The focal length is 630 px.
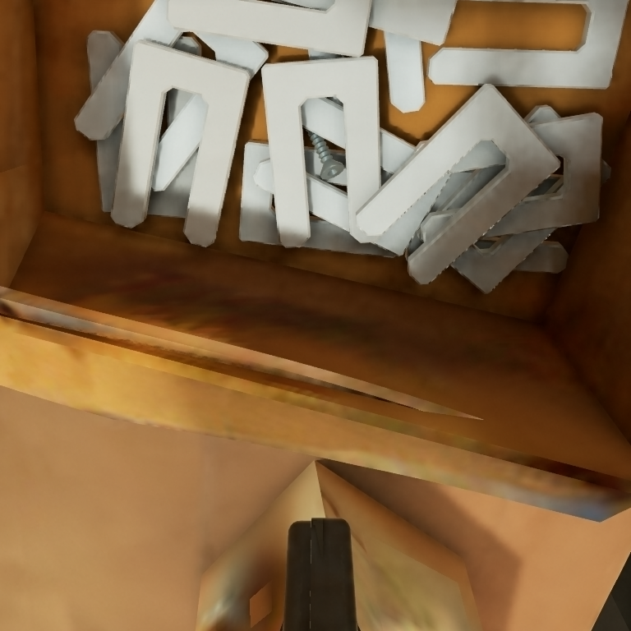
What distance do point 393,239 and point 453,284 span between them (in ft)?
0.10

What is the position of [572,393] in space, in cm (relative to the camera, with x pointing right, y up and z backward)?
(6.5, -2.0, -15.8)

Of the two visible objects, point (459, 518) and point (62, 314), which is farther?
point (459, 518)

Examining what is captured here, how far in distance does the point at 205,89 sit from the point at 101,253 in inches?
2.05

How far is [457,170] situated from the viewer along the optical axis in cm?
17.2

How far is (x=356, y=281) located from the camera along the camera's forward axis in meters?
0.20

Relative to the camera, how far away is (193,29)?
0.514ft

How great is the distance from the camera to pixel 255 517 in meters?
0.26

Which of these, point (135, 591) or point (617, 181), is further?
point (135, 591)

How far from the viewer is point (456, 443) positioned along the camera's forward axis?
12.5 cm

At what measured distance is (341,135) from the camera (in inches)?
6.79

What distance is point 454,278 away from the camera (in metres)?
0.20

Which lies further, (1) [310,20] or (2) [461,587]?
(2) [461,587]

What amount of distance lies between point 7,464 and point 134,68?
0.540ft

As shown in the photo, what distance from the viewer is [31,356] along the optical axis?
5.36 inches

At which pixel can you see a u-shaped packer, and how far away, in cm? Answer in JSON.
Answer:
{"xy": [281, 86], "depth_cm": 16.2}

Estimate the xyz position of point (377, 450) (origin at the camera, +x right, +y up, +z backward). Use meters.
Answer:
(0.014, -0.031, -0.143)

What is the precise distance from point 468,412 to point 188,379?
6.1cm
